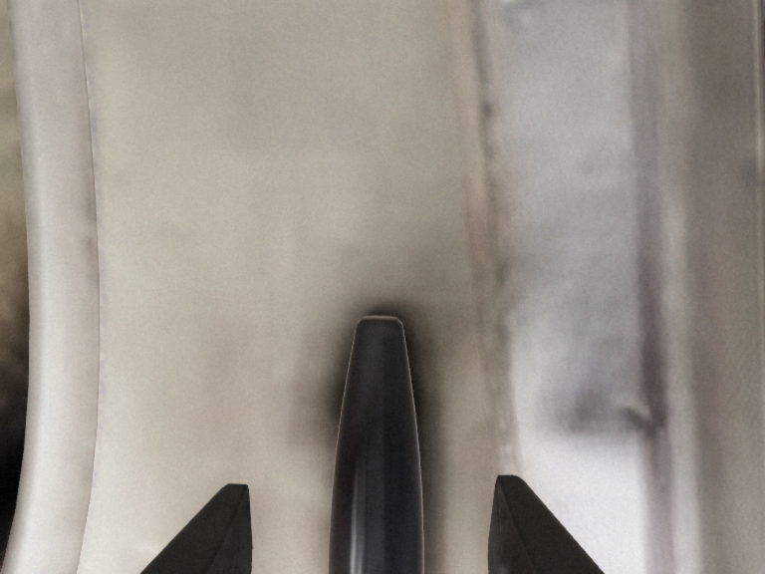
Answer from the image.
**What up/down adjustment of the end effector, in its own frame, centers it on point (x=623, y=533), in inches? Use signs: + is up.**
-0.4

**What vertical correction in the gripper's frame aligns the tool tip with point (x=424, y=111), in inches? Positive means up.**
1.8

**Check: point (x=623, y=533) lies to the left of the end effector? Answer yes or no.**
no

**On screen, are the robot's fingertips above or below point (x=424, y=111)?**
below

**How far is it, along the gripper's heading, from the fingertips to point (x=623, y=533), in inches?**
0.3

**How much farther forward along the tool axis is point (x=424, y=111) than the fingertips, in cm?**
2.9

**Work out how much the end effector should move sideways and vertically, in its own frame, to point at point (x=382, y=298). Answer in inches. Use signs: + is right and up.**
0.1, 0.8

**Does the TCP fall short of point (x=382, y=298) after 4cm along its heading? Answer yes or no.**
no

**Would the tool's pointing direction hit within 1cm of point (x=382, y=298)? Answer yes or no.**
no

